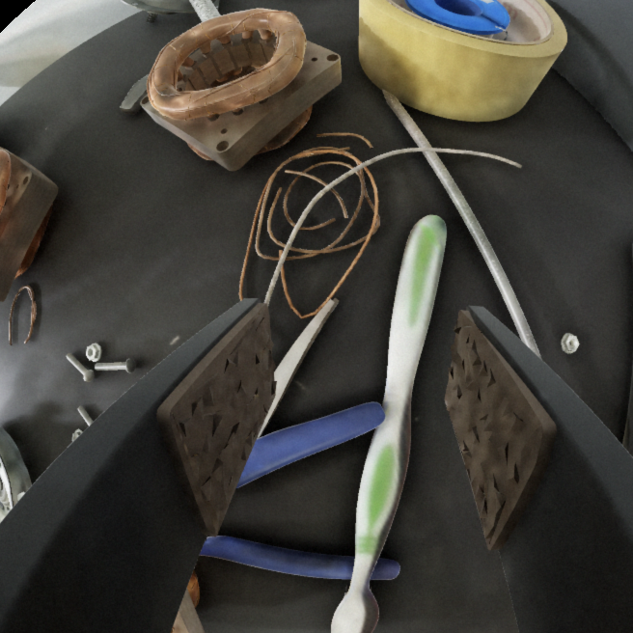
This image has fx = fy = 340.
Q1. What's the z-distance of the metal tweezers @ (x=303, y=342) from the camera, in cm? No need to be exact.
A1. Approximately 13 centimeters.

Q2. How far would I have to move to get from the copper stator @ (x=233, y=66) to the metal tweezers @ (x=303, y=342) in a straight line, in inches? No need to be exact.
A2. They're about 6 inches apart.

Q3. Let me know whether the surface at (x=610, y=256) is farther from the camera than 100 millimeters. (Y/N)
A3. Y.

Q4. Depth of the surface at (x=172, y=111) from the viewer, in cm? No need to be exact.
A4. 11 centimeters or so.

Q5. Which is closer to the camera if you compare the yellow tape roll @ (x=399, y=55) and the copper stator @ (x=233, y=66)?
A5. It's the yellow tape roll.

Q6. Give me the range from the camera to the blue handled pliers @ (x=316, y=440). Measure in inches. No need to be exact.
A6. Roughly 5 inches.

